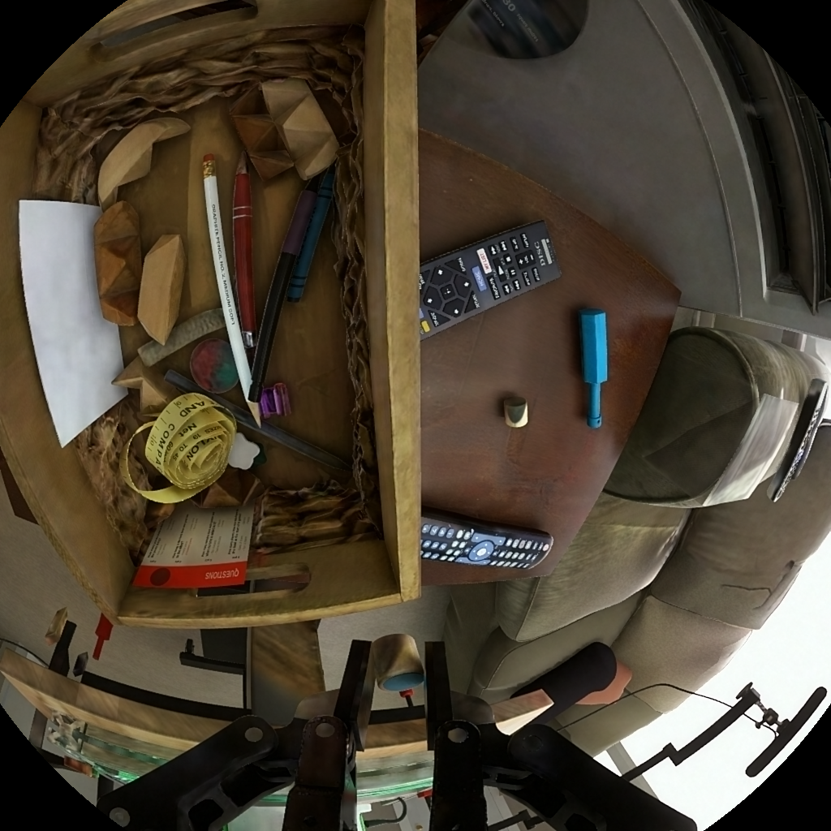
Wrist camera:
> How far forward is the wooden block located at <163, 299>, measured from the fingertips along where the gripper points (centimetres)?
6.0cm.
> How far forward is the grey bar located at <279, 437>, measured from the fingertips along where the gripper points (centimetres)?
11.6cm.
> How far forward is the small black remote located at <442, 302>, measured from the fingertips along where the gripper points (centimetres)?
12.0cm.
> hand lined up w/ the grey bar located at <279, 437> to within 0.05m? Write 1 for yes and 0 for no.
0
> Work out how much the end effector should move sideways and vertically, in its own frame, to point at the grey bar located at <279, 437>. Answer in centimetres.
Left 8.3cm, up 6.5cm.
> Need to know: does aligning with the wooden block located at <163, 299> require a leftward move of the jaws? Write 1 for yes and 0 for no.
1
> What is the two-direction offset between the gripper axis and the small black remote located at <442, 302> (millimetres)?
Right 23mm, up 150mm.
